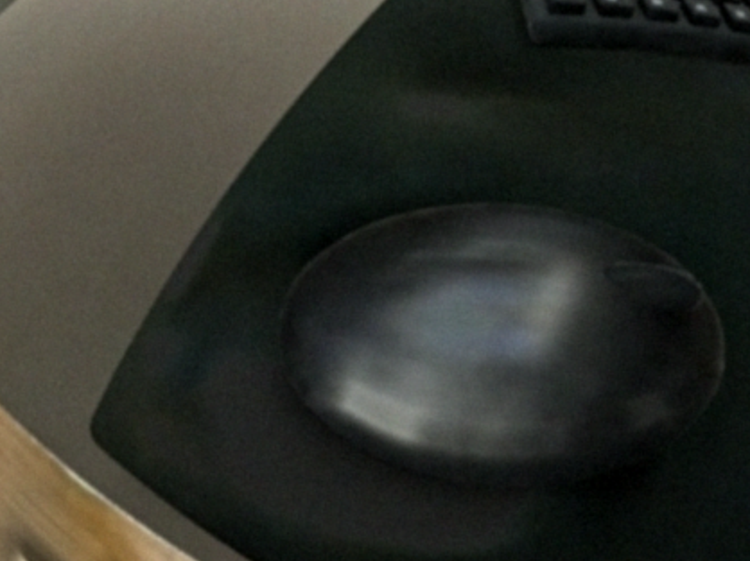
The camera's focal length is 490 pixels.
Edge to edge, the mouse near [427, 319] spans 0.052 m.
